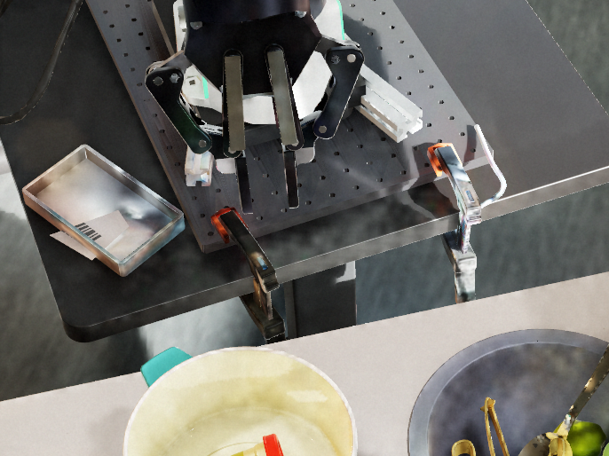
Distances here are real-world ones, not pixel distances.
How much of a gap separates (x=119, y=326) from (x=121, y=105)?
28.7 cm

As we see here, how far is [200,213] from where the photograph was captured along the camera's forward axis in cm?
155.4

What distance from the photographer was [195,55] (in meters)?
0.957

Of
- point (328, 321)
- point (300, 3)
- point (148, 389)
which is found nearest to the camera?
point (148, 389)

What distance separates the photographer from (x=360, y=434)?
3.096ft

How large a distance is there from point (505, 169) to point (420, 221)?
0.110 meters

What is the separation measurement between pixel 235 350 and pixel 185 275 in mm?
642

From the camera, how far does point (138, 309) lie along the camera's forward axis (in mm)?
1493

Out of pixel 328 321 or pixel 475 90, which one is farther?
pixel 328 321

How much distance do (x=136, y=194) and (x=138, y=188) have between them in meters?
0.011

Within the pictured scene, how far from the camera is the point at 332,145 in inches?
63.31

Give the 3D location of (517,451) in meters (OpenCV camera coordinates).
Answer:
(0.134, 0.141, 0.999)

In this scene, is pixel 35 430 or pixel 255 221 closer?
pixel 35 430

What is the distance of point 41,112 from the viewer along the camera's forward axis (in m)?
1.675

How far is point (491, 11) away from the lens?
1.751 metres

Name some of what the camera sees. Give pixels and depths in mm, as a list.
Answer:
- long rubber band [486,410]: 957 mm
- golden-yellow looped band [554,445]: 965 mm
- shallow rectangular container [83,195]: 1588 mm

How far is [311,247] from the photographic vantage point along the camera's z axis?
5.038 feet

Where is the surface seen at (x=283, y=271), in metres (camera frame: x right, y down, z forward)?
(-0.020, 0.042, 1.526)
